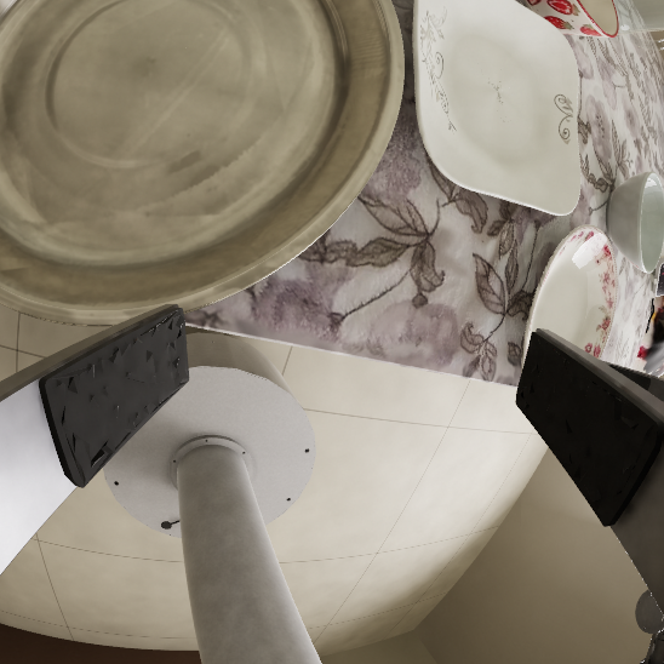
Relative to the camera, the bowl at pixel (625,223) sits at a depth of 24.7 cm.
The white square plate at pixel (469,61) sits 16.8 cm from the camera.
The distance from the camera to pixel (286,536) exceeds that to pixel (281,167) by 108.6 cm.
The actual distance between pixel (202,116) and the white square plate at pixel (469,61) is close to 17.4 cm.
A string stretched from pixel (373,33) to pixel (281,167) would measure 8.6 cm.
